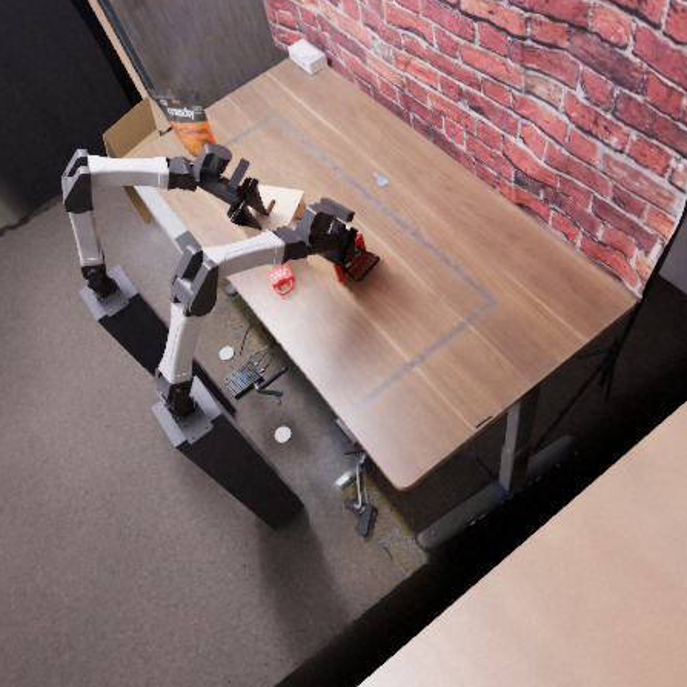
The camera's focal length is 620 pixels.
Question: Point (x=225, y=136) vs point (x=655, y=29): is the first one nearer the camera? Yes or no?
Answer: No

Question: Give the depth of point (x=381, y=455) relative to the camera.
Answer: 141 centimetres

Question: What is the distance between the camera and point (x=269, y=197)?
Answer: 172 centimetres

